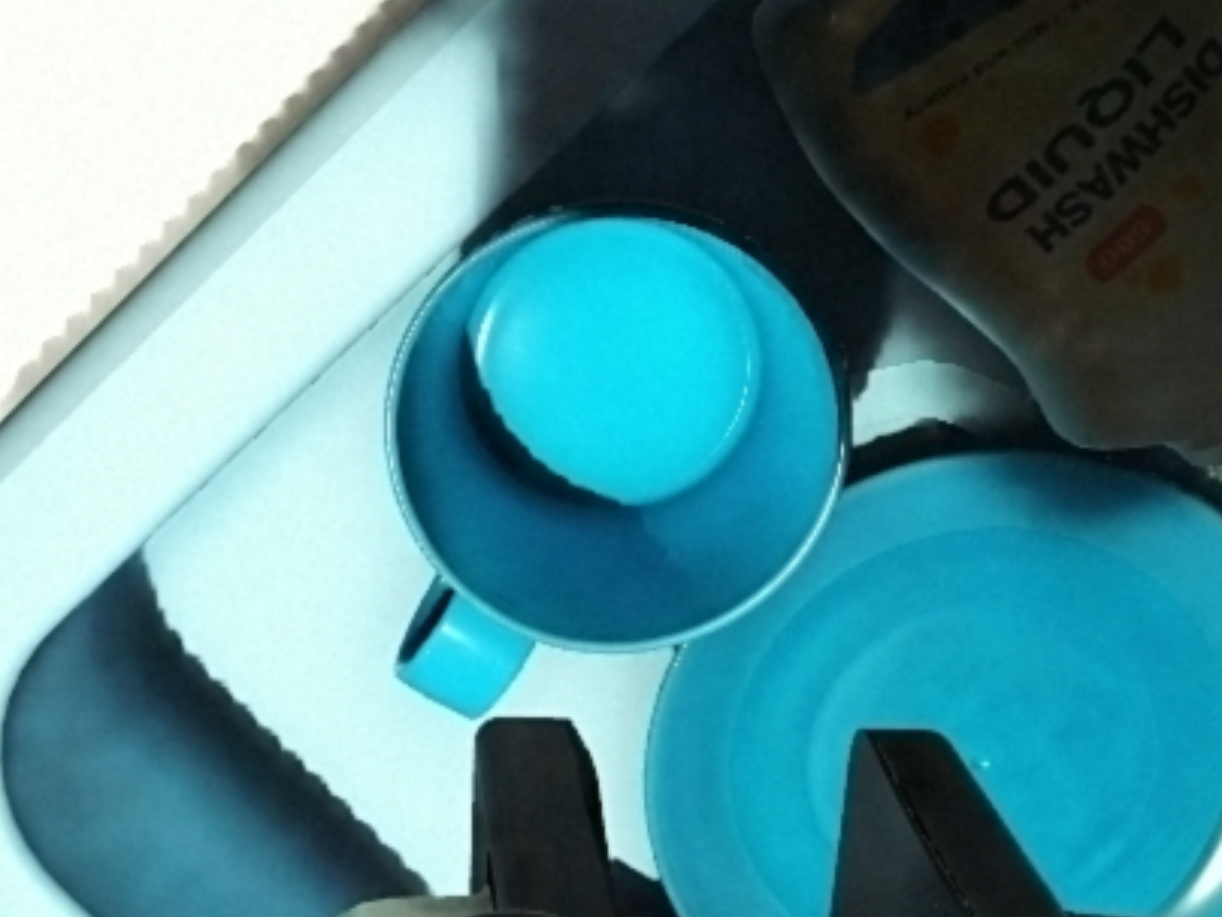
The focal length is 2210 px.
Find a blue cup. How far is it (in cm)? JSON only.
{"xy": [615, 349], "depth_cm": 31.1}
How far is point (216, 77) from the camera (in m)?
0.349
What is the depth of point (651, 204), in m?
0.266
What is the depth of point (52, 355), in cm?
36.6
